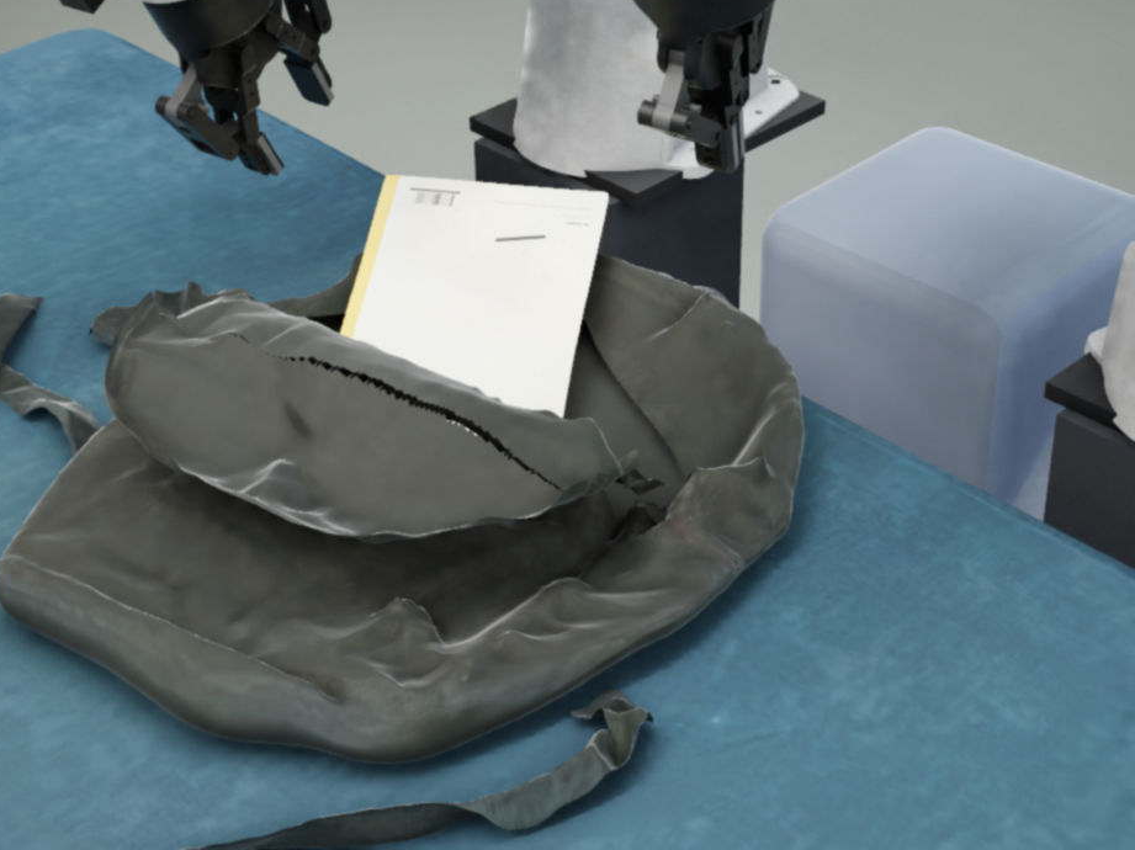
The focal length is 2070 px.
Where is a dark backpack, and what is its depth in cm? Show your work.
Position in the image: (250, 455)
Edges: (5, 550), (800, 460)
Apparent size = √((800 - 5)² + (550 - 460)²) = 800 px
Real size ≈ 41.7 cm
Depth = focal length × real size / apparent size = 2070 × 41.7 / 800 = 107.9 cm
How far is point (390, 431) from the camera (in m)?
1.038
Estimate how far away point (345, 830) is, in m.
0.906
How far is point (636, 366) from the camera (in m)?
1.225
